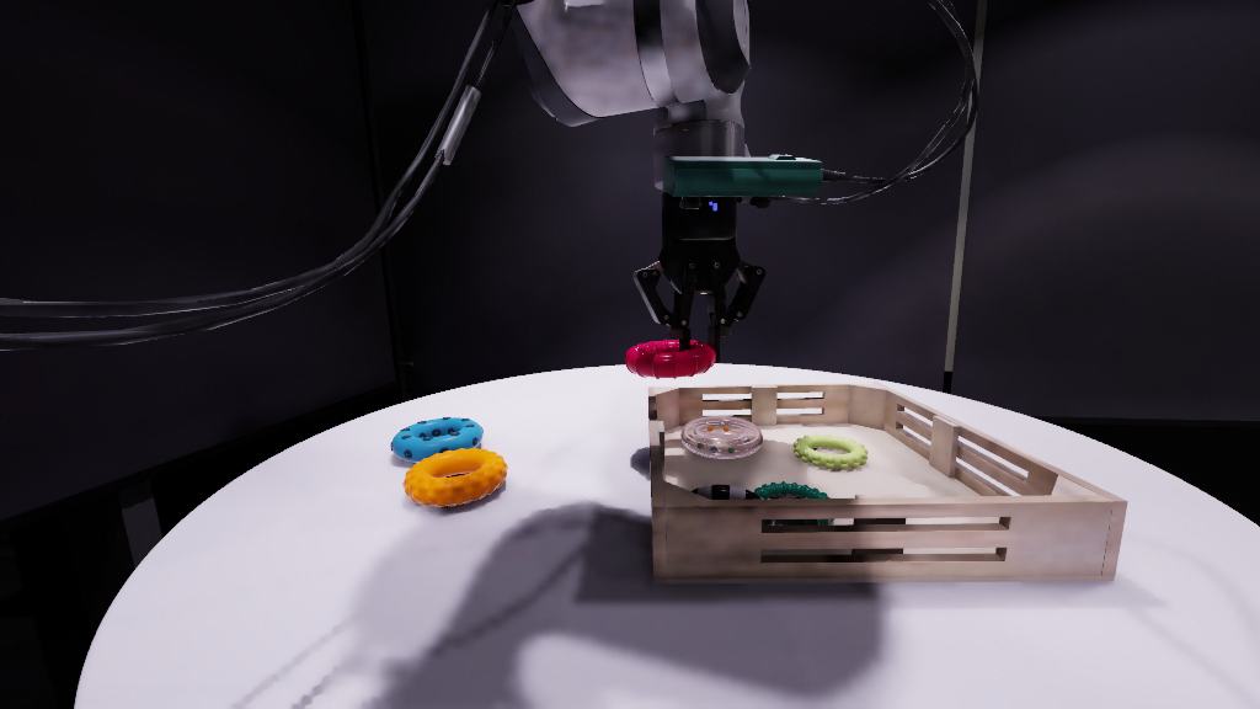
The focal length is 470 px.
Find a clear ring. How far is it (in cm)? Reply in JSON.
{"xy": [741, 437], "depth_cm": 46.5}
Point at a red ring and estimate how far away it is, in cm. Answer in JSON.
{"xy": [693, 363], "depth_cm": 44.9}
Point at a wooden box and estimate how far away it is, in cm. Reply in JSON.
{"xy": [909, 484], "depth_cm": 40.4}
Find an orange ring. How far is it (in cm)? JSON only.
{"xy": [463, 489], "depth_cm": 39.0}
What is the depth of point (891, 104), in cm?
139.6
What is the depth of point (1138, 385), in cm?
141.6
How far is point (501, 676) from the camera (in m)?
0.228
